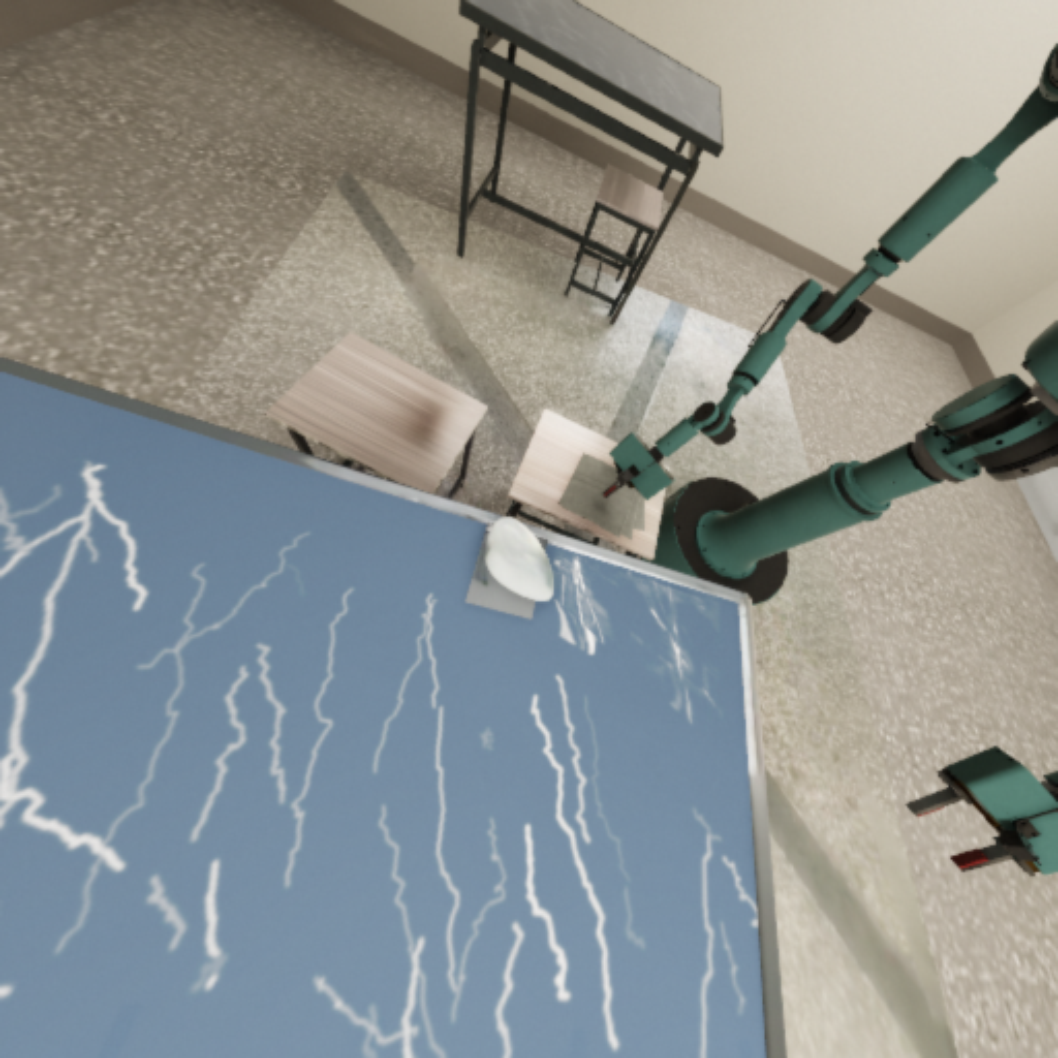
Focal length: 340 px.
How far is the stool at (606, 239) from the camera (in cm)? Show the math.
Physical size ≈ 30.1 cm
Opposite edges: (584, 231), (644, 252)
Size in pixels = √((644 − 584)² + (252 − 231)²) = 64 px
Distance = focal length × physical size / size in pixels = 340 × 30.1 / 64 = 159.9 cm
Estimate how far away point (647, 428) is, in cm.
166.4
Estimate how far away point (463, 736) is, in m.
0.350
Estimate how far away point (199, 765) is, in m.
0.291
